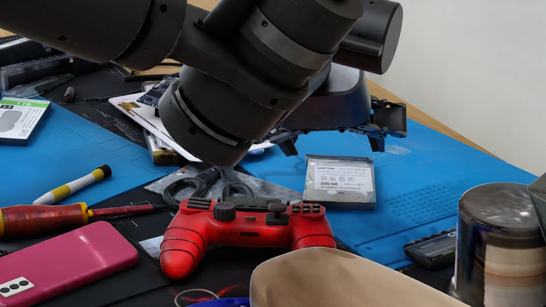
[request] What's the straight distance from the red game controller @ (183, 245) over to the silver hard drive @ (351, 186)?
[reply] Looks like 0.8 feet.
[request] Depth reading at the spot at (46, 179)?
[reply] I'd estimate 5.4 feet.
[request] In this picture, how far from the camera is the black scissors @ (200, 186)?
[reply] About 5.3 feet from the camera.
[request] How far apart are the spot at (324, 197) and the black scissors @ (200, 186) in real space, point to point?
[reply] I'd say 0.4 feet.
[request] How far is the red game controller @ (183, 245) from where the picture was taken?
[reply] Roughly 4.8 feet.
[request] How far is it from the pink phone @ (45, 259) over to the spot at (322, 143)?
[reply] It comes to 1.3 feet.
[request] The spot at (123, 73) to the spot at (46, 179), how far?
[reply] That's roughly 1.0 feet.
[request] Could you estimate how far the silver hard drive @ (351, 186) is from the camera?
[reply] I'd say 5.3 feet.
